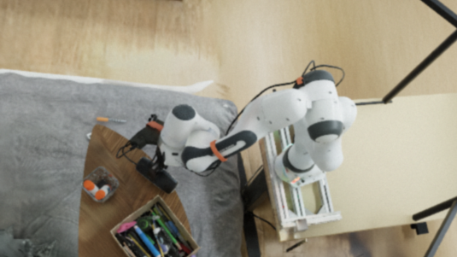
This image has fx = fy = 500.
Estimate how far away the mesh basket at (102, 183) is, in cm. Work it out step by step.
Real size ~ 10.4 cm
Edges: (89, 174), (111, 195)
Apparent size = sqrt((111 - 89)**2 + (195 - 174)**2) = 30 px
Depth = focal length * real size / apparent size = 500 * 10.4 / 30 = 173.3 cm
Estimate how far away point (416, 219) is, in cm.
227.0
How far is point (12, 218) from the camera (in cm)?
209.9
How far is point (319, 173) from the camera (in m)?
2.134
